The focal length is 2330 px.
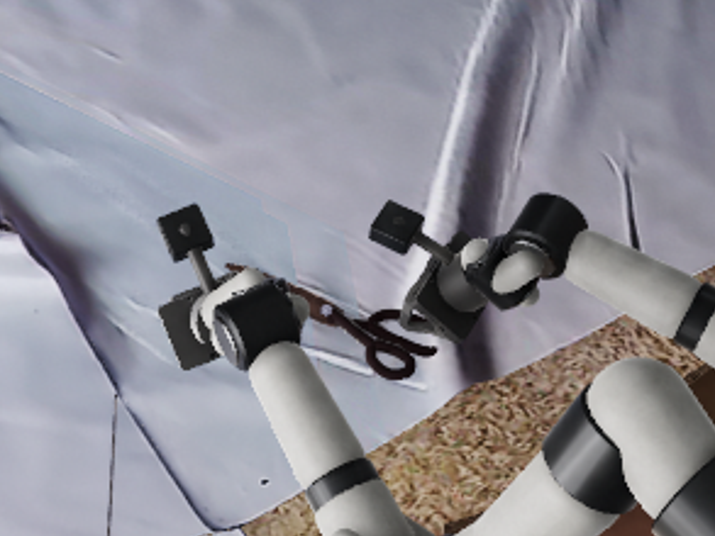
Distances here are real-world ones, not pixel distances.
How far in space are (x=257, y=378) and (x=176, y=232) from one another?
218mm

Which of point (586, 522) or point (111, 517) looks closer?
point (586, 522)

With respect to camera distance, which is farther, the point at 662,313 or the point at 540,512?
the point at 662,313

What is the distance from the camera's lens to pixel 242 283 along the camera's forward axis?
2.076m

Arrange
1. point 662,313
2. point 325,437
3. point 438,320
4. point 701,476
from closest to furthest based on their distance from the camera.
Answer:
1. point 701,476
2. point 325,437
3. point 662,313
4. point 438,320

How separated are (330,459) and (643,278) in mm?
360

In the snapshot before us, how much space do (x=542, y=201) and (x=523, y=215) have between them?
0.075 feet

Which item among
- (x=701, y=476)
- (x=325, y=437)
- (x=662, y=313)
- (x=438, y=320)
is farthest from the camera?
(x=438, y=320)

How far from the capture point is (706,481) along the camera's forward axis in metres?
1.718

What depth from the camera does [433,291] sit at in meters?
2.275

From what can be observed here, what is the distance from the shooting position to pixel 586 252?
84.05 inches

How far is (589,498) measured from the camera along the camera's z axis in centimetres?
177.6

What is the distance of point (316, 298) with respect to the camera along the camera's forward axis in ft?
7.861

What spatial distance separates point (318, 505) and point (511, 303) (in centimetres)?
32.7

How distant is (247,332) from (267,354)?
0.025m

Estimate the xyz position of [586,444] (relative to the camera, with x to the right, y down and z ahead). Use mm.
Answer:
(174, 134, 1762)

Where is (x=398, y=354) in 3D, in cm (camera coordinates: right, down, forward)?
(4.2, 8.7, 235.0)

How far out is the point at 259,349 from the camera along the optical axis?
2.001 metres

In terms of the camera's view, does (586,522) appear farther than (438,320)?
No

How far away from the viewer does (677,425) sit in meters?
1.739

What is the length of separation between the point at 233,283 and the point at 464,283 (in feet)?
0.875

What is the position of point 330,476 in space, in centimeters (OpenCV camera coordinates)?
(-2.2, 17.4, 195.5)

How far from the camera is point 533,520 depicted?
1811mm
